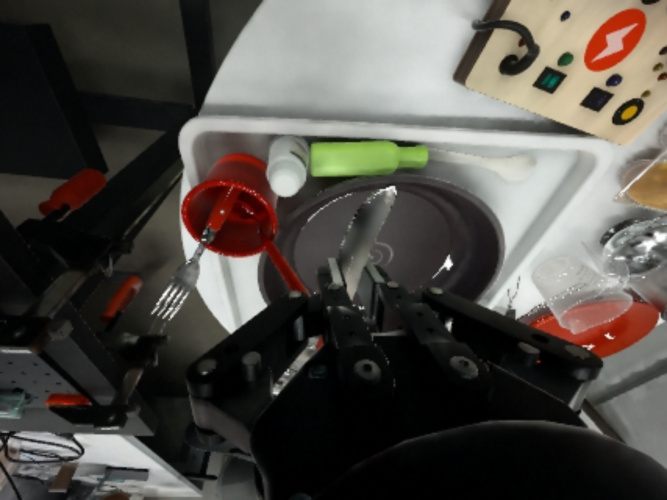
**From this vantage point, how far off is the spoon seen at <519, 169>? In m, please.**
Roughly 0.328 meters from the viewpoint.

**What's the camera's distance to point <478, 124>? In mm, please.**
Somewhere near 298 millimeters.

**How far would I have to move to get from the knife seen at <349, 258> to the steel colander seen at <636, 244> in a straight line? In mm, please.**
Roughly 500 millimeters in a straight line.

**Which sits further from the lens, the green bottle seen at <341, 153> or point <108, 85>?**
That's point <108, 85>.

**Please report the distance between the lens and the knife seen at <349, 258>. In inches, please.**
I'd say 5.9 inches.

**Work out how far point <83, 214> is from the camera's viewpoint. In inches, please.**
Estimated at 14.6 inches.

